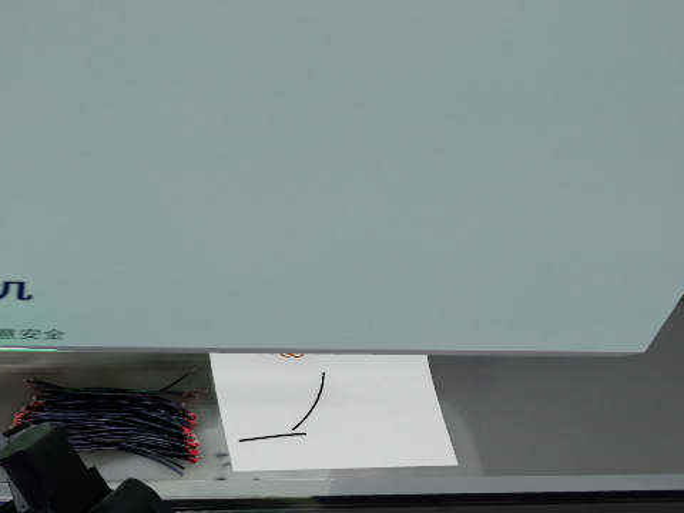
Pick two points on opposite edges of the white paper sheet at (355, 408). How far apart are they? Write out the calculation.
Real size ≈ 29.5 cm
Edge pixels: (221, 412), (440, 406)
Apparent size = √((440 − 221)² + (412 − 406)²) = 219 px
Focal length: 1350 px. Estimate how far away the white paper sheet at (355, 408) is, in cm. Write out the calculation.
Depth = focal length × real size ÷ apparent size = 1350 × 29.5 ÷ 219 = 181.8 cm
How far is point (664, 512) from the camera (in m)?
1.777
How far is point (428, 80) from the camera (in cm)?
109.4
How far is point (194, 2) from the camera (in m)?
1.000
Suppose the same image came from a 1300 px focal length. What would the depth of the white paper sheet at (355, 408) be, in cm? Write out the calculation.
Depth = focal length × real size ÷ apparent size = 1300 × 29.5 ÷ 219 = 175.1 cm
